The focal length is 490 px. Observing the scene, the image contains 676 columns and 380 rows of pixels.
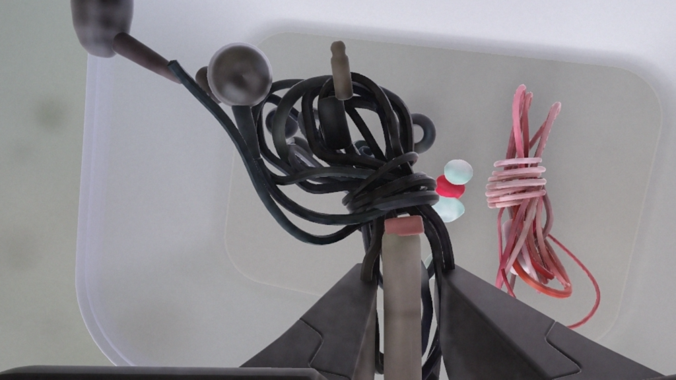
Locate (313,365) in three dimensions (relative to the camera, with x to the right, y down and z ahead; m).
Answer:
(-0.003, 0.022, 0.061)

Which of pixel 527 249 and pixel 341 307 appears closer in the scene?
pixel 341 307

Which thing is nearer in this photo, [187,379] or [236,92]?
[187,379]

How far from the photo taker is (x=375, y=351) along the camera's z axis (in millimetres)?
95

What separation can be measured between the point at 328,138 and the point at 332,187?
0.41 inches

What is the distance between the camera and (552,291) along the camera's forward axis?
137mm

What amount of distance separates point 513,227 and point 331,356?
0.093m

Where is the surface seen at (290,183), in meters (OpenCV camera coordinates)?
(-0.009, -0.001, 0.096)

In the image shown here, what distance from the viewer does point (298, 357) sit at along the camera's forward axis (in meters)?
0.064

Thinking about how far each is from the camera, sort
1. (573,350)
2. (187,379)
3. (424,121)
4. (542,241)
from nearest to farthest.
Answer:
(187,379)
(573,350)
(542,241)
(424,121)

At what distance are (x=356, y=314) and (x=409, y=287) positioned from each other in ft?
0.062

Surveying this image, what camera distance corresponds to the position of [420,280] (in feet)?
0.314

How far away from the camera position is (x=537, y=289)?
0.138 m

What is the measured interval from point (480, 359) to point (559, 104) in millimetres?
97

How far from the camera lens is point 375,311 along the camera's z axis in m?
0.092

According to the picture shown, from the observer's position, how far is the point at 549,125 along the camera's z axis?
144mm

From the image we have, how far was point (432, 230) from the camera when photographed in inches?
3.93
